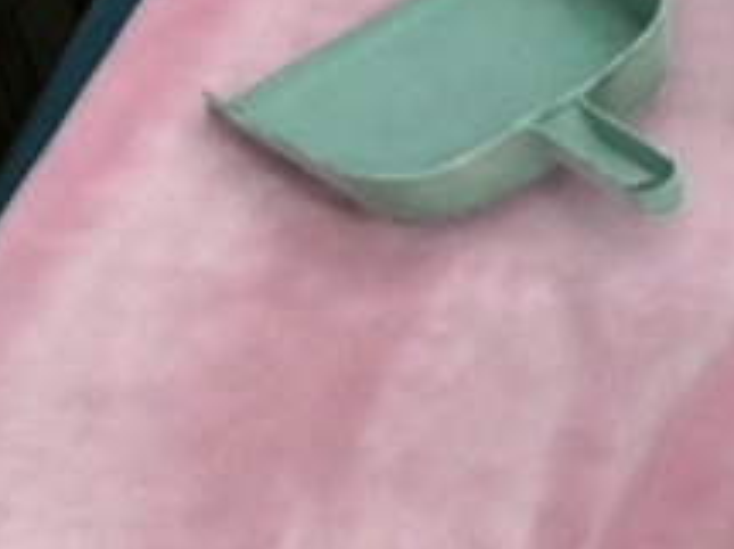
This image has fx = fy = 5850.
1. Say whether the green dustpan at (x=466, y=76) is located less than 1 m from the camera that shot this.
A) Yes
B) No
B)
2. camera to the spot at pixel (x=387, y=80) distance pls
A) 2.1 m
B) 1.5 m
A)
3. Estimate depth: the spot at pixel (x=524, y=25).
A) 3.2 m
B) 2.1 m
B)
